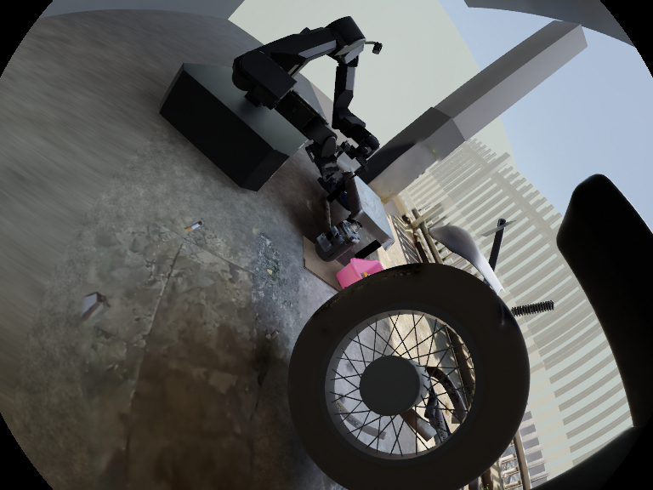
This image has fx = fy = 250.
Operator: Quick one: the spot at pixel column 200, row 128 nearer the lens than the spot at pixel column 279, row 94? Write 1 for yes and 0 for no.
Robot: 0
Operator: Could you estimate how far the grey metal compressor @ column 337, row 243 is from the camera, in millimetres? Tell me briefly.
Robot: Close to 1048 mm.
Operator: Is the brown cardboard sheet @ column 326, row 276 less than 2000 mm out from the lens? Write 1 for yes and 0 for no.
Robot: 1
Operator: Find the distance between the spot at pixel column 248, row 138 and the camera. Answer in millimetres. Tell me briefly.
Robot: It's 806 mm away.
Operator: Camera-wise, the spot at pixel column 332, row 38 or the spot at pixel column 178, row 116, which is closer? Tell me briefly.
Robot: I'd say the spot at pixel column 332, row 38.
Operator: What's the range from the camera to the spot at pixel column 286, row 113, in millimetres? Tell me briefly.
Robot: 645 mm, roughly.
